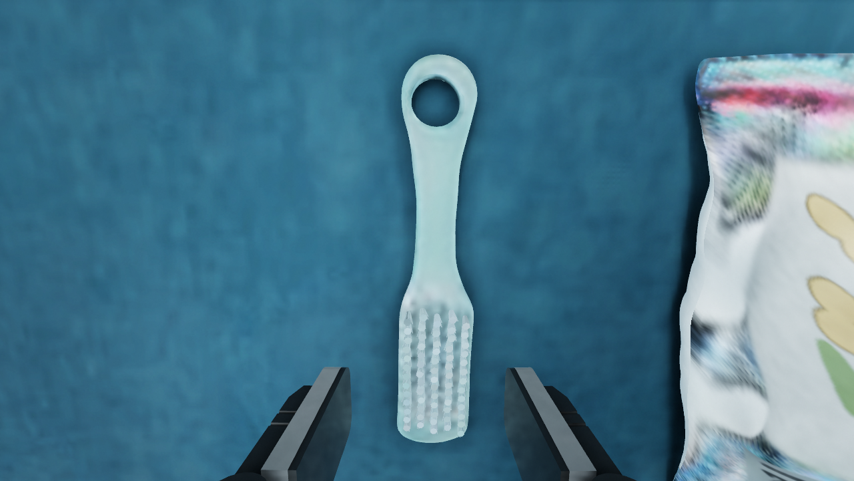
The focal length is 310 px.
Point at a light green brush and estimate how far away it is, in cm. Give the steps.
Pixel: (436, 394)
Edge pixels: (434, 442), (439, 54)
Span in the image = sqrt((439 - 434)**2 + (442 - 54)**2) = 388 px
Real span ~ 15.4 cm
Depth = focal length * real span / span in the image = 310 * 15.4 / 388 = 12.3 cm
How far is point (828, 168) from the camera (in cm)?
9.2
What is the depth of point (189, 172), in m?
0.13
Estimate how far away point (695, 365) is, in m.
0.12
